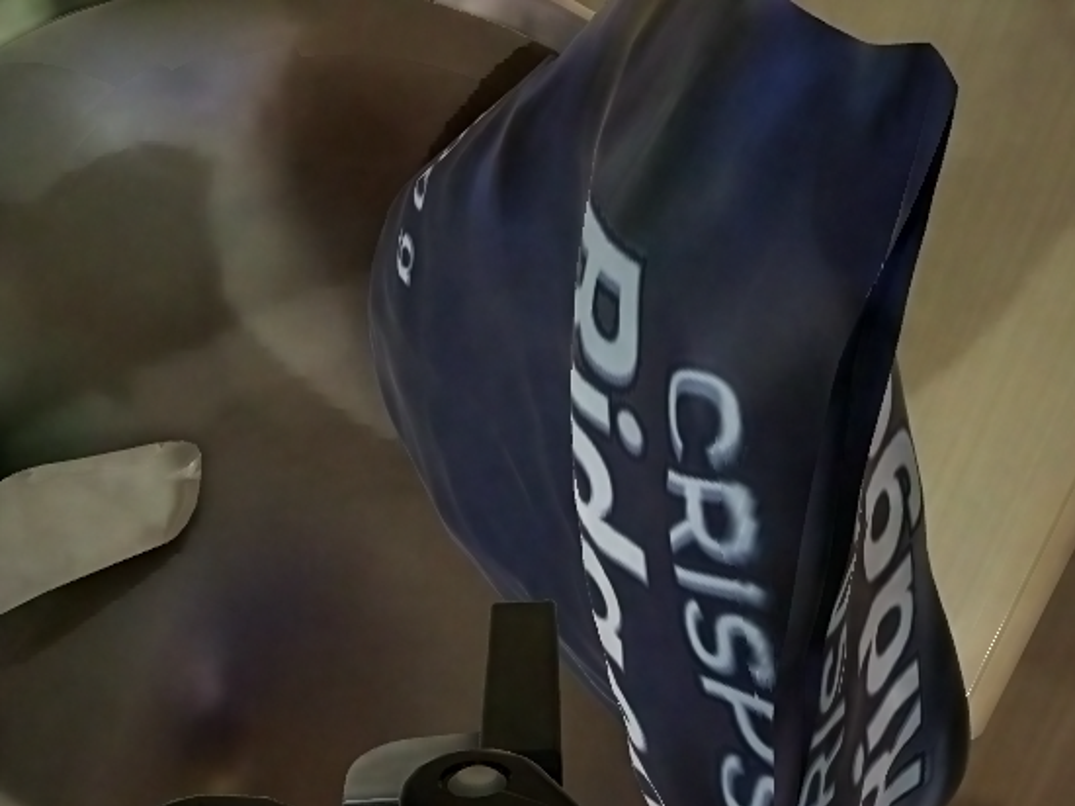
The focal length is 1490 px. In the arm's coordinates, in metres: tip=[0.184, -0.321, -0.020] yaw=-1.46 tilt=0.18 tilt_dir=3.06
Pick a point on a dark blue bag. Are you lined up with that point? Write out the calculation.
Dark blue bag: at (688, 323)
Spot straight below the gripper: (786, 479)
Gap right in the picture ≈ -0.013 m
Gap up in the picture ≈ 0.019 m
Picture right, in the arm's axes = (cos(yaw), sin(yaw)) = (cos(-1.46), sin(-1.46)) = (0.111, -0.994)
Picture up, in the arm's axes = (-sin(yaw), cos(yaw)) = (0.994, 0.111)
Move = gap right * picture right + gap up * picture up = -0.013 * (0.111, -0.994) + 0.019 * (0.994, 0.111) = (0.017, 0.015) m
Target = tip + move = (0.184, -0.321) + (0.017, 0.015) = (0.201, -0.306) m
Length of the move = sqrt(0.017^2 + 0.015^2) = 0.023 m
Lined up (within 0.02 m)? 0.023 >= 0.02, so no
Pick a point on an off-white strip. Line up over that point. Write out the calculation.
Off-white strip: at (61, 517)
Spot straight below the gripper: (786, 479)
Gap right in the picture ≈ -0.186 m
Gap up in the picture ≈ -0.124 m
Picture right, in the arm's axes = (cos(yaw), sin(yaw)) = (cos(-1.46), sin(-1.46)) = (0.111, -0.994)
Picture up, in the arm's axes = (-sin(yaw), cos(yaw)) = (0.994, 0.111)
Move = gap right * picture right + gap up * picture up = -0.186 * (0.111, -0.994) + (-0.124) * (0.994, 0.111) = (-0.144, 0.171) m
Target = tip + move = (0.184, -0.321) + (-0.144, 0.171) = (0.040, -0.150) m
Length of the move = sqrt((-0.144)^2 + 0.171^2) = 0.224 m
Lined up before the move (within 0.02 m)? 0.224 >= 0.02, so no
